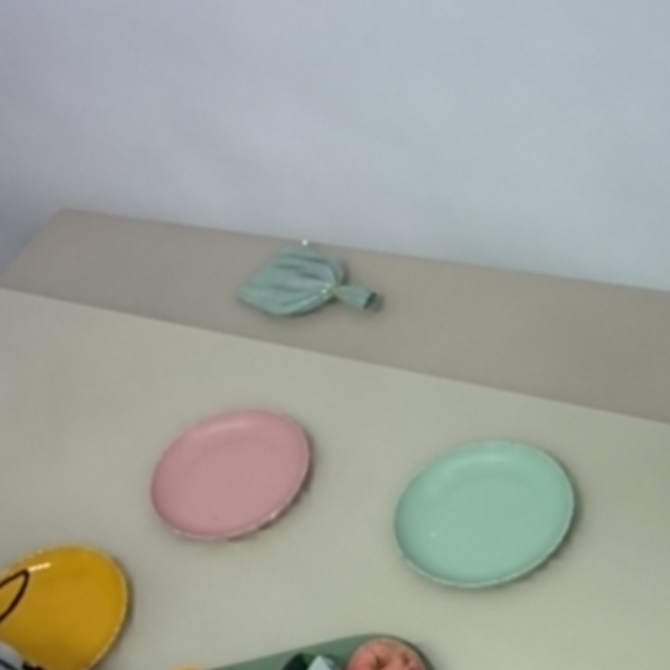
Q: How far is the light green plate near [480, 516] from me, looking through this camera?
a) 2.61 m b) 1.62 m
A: b) 1.62 m
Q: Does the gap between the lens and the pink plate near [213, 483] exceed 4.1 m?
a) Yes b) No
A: b) No
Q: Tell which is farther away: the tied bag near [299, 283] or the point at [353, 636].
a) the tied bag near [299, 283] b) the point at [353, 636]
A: a) the tied bag near [299, 283]
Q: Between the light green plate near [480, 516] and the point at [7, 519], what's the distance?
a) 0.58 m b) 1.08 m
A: a) 0.58 m
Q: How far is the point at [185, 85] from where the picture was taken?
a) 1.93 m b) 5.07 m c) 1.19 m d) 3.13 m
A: a) 1.93 m
